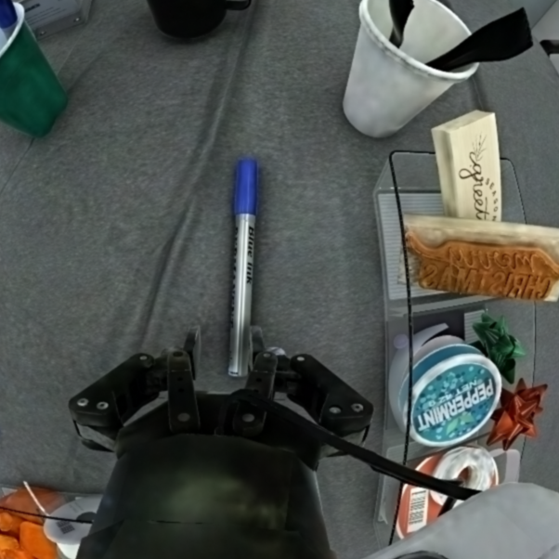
Q1. Left of the end effector or right of it, where's pixel (165, 159)? Use a full sentence.
A1. To reach pixel (165, 159), the hand has to go left.

Q2. Is pixel (342, 228) to your left, gripper-wise?
A2. no

Q3. What's the forward offset of pixel (342, 228) from the fingertips along the tool axis? No need to be exact. Use a full sentence.
A3. Pixel (342, 228) lies ahead of the gripper tips, along the gripper axis, by 4 centimeters.

Q4. Moving forward 3 centimeters along where it's aimed, does the hand stay short of pixel (165, 159)?
A4. yes

